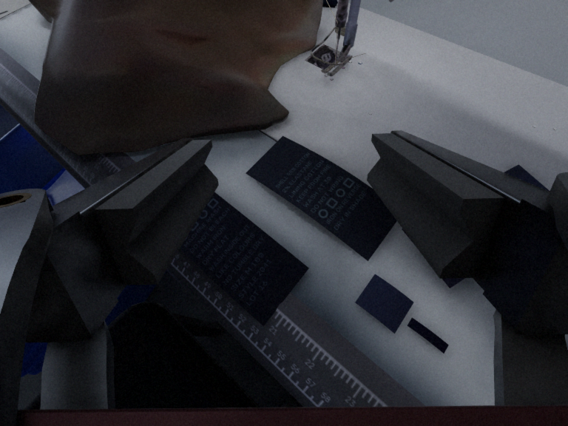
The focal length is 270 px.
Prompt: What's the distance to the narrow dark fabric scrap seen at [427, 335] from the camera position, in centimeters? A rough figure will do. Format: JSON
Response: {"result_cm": 14}

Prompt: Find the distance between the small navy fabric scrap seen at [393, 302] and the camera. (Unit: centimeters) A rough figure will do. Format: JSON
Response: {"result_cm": 14}

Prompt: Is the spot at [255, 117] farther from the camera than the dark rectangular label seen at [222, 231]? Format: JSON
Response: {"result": true}

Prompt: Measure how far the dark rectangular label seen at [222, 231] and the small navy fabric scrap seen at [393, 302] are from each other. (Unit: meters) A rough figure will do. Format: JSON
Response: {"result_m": 0.10}

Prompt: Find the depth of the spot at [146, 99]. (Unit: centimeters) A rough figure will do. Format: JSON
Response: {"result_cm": 21}

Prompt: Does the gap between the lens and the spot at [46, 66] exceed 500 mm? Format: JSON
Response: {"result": false}

